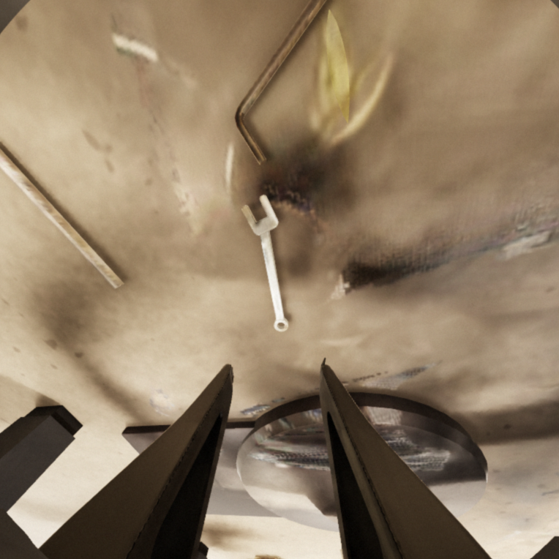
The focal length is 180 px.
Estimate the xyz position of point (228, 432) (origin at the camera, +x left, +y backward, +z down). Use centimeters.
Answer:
(6.1, -22.1, 18.4)

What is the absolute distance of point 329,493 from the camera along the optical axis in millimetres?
203

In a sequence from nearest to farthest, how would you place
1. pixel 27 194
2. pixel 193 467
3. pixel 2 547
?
pixel 2 547, pixel 193 467, pixel 27 194

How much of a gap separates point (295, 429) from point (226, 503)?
0.277 m

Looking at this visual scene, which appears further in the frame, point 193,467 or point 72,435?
point 72,435

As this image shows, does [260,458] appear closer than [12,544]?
No

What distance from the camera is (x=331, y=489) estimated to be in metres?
0.202

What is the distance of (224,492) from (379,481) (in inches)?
15.46

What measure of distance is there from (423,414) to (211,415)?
8.26 inches

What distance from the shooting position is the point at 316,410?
18.0cm

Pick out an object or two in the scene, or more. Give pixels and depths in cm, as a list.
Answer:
- long rod [23,183]: 12.4 cm

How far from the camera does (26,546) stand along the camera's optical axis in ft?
0.027

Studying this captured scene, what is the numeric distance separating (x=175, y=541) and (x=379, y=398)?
7.19 inches

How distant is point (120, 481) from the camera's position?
0.144 feet

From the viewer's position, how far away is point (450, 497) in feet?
0.687

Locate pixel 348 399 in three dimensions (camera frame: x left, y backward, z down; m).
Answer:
(-0.027, -0.070, 0.046)

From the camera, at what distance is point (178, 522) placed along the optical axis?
0.063 meters

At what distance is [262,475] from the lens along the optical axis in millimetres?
226
